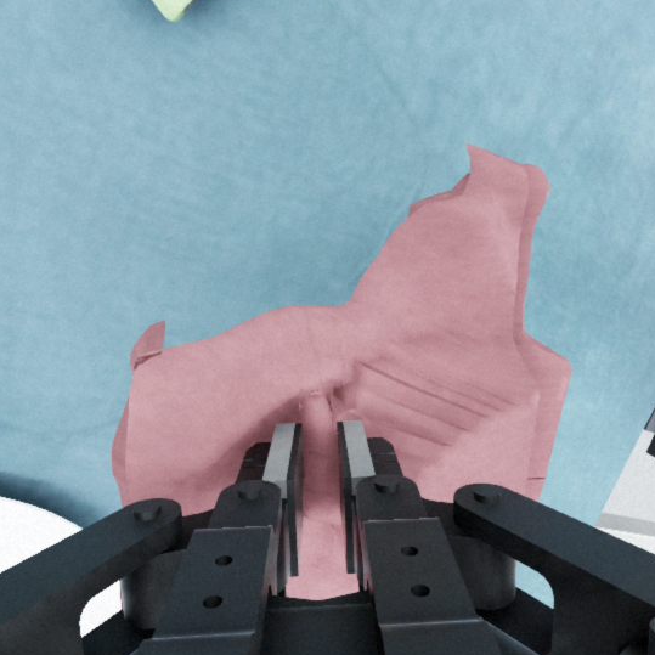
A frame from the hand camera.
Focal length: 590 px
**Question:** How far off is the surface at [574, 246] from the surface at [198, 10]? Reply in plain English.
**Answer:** Estimated: 236 mm.

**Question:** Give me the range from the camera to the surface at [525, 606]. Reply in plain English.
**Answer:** It's about 108 mm away.

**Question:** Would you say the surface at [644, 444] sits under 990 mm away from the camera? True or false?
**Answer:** false

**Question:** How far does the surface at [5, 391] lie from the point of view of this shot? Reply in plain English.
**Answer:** Approximately 272 mm.

